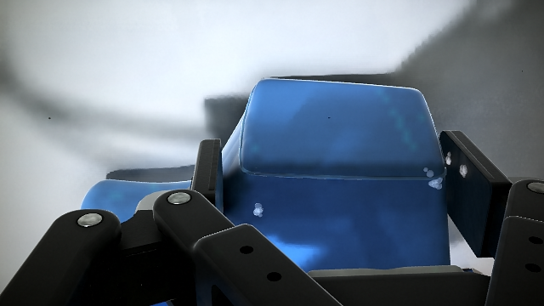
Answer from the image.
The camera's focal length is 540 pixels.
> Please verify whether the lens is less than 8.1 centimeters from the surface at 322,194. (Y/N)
N
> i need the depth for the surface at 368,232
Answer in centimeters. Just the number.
15.6
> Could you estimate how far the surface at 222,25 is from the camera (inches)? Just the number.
6.6
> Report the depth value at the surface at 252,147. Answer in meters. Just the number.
0.153
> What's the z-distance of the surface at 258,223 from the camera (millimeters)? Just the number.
157
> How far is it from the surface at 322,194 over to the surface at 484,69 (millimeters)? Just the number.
94
